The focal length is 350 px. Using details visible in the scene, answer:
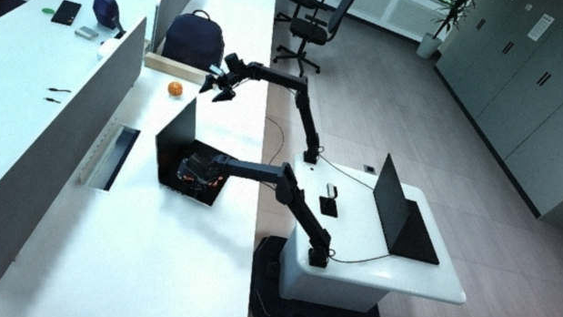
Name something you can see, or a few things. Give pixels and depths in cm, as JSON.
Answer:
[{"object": "small grey flat box", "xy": [80, 32], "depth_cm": 189.5}, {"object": "hatch cover", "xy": [95, 163], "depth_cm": 134.3}, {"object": "laptop", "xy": [396, 228], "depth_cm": 147.9}, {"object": "black flat rectangle", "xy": [65, 11], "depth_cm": 201.9}, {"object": "long light brown block", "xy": [188, 72], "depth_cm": 192.8}, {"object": "dark rucksack", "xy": [197, 45], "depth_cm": 191.5}]

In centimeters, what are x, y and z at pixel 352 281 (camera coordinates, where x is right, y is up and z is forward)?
(28.1, -48.4, 137.8)

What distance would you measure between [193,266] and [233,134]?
0.763 meters

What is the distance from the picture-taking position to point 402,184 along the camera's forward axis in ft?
6.481

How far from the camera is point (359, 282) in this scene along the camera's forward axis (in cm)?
138.5

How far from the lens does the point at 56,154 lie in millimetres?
1067

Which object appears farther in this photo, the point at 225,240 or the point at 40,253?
the point at 225,240

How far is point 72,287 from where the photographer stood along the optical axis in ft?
3.296

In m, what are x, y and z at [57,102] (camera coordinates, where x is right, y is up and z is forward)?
(-0.953, 0.238, 1.498)

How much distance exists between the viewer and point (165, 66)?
1.913 metres

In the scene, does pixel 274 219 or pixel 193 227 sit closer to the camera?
pixel 193 227

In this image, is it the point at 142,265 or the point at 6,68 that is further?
the point at 6,68

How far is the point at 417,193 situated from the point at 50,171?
5.644 ft

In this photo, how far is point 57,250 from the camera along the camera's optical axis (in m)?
1.065

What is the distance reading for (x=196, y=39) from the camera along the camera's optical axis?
1.906m

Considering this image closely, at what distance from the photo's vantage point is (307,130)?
5.531 feet

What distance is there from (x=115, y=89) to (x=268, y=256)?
47.51 inches

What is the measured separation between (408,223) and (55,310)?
1.450 m
